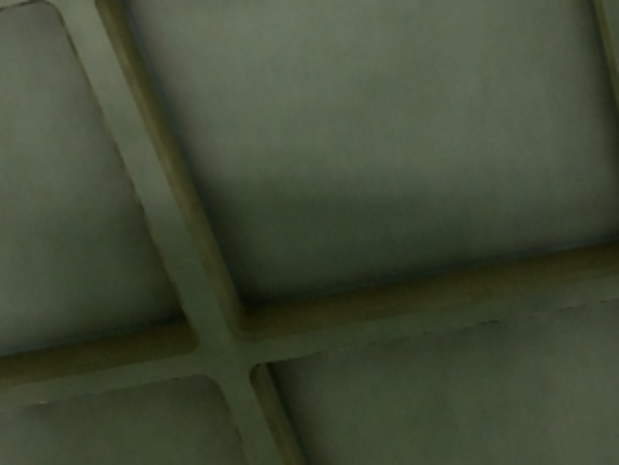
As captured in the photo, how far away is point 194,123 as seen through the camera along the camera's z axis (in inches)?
3.83

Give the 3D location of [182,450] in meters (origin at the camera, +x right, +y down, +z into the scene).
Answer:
(-0.009, 0.015, 0.114)

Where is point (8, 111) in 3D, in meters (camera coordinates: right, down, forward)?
(-0.018, -0.007, 0.098)

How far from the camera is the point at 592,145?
96 mm

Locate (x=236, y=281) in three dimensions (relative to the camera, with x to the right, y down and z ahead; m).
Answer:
(-0.005, 0.003, 0.104)

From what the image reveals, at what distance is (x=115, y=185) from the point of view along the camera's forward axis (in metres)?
0.10

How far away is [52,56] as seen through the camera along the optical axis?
9.5 cm

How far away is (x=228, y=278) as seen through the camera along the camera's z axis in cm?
10.4

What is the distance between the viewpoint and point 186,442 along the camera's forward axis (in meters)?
0.11

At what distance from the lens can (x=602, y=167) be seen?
0.10 meters

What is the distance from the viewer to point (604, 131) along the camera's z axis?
0.10 metres

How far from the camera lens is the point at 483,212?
10.0 cm
